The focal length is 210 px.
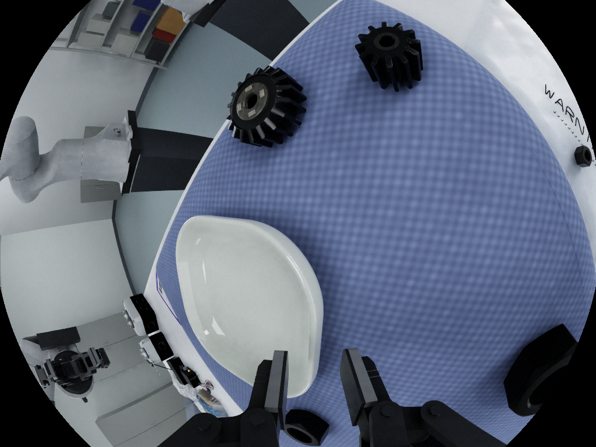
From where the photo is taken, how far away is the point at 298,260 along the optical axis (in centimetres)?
10.4

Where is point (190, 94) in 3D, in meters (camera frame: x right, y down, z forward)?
(-0.923, -1.108, 1.402)

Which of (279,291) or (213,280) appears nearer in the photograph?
(279,291)

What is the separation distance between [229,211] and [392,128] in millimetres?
128

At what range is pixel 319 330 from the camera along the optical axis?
106mm

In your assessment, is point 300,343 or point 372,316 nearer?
point 372,316

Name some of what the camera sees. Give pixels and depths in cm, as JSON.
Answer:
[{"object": "white plate", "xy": [230, 272], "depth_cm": 16.1}, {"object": "button box", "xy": [157, 342], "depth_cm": 38.3}, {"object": "black electronic module", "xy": [171, 362], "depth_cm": 35.7}]

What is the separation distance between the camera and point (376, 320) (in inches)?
4.25

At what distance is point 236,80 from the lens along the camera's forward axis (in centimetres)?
111.2

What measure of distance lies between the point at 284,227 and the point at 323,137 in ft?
0.20

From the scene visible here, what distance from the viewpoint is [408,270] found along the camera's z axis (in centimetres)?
9.7

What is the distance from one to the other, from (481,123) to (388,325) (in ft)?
0.40

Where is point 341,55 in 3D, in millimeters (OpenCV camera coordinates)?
(26, -102, 97)

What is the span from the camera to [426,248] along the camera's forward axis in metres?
0.09

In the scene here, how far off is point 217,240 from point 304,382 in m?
0.13

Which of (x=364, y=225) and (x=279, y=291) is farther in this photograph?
(x=279, y=291)

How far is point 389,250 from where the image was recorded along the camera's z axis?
0.10m

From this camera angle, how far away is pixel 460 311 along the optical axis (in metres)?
0.08
